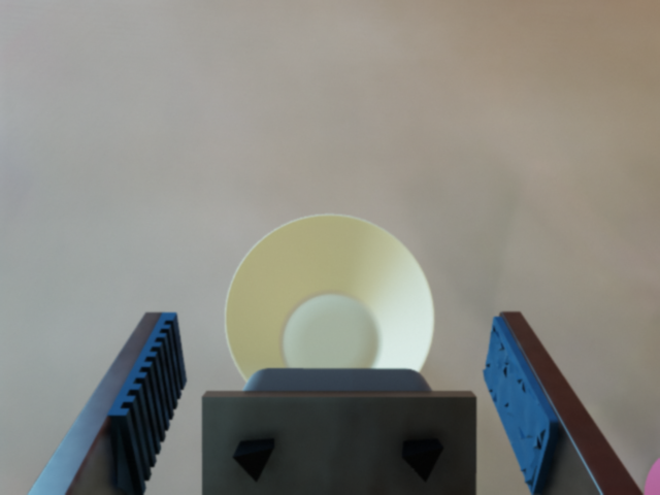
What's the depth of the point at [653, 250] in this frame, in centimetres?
28.1 centimetres
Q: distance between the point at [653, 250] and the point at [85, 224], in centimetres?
31.1 centimetres
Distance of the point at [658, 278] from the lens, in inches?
10.9 inches
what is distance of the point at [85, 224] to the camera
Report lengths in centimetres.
28.8 centimetres
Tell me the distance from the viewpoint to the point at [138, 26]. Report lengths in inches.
12.9 inches
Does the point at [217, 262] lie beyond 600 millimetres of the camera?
no
